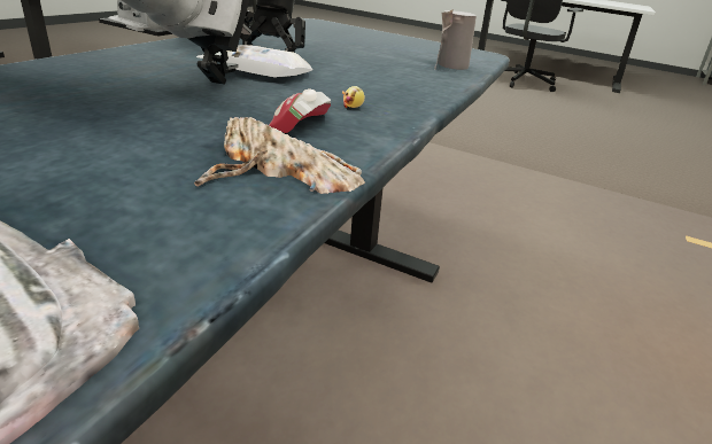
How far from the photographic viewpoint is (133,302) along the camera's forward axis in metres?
0.367

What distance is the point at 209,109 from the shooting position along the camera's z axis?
2.365ft

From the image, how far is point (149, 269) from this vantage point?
0.402m

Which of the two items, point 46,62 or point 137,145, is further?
point 46,62

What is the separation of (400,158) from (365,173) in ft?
0.263

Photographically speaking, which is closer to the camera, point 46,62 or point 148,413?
point 148,413

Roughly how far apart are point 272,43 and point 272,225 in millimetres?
847

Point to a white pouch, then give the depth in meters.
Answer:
[296,65], 0.870 meters

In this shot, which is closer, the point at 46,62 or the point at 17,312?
the point at 17,312

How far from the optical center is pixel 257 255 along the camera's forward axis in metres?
0.424

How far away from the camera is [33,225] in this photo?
0.444 metres

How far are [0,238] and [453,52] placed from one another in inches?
36.57

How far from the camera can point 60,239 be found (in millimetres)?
430

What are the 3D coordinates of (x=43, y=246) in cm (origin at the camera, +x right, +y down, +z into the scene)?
(-26.1, 1.6, 42.1)

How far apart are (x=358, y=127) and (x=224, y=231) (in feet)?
1.045

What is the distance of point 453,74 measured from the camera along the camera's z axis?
3.410ft

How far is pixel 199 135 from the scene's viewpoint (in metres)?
0.634

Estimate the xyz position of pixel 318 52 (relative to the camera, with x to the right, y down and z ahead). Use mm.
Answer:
(-94, -427, 1115)
